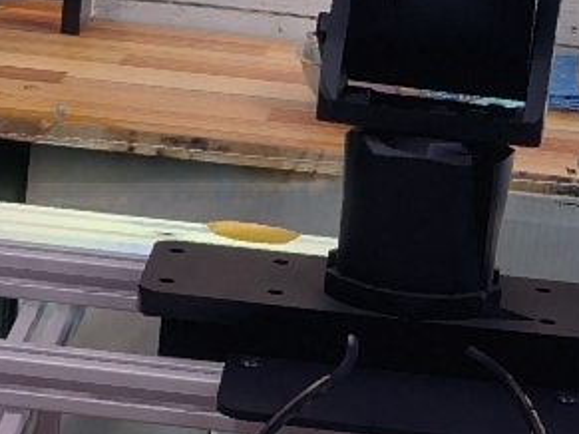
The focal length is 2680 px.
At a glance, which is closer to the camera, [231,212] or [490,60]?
[490,60]

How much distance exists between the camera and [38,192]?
4.262 feet

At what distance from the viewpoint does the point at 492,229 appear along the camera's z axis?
0.977 meters

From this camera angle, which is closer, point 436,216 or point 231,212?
point 436,216

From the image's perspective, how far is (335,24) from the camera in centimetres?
97.6

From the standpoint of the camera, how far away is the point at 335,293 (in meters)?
0.982

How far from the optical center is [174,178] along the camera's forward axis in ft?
4.223

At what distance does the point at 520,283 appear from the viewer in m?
1.026

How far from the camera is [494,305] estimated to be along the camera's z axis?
0.978 metres

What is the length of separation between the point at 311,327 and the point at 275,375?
0.079ft

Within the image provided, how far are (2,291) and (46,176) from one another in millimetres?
211

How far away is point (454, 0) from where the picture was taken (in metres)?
0.962

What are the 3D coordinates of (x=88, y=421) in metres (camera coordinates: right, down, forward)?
(-0.100, 0.101, 1.325)

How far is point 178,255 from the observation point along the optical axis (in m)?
1.017

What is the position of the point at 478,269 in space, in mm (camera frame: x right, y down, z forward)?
(69, 19, 978)

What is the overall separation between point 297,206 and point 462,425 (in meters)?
0.366

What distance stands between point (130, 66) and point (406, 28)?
453 millimetres

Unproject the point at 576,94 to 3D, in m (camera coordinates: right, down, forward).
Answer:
(0.148, -0.063, 1.398)

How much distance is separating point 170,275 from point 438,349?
0.338ft

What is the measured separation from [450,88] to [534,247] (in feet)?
0.975

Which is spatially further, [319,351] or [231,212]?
[231,212]
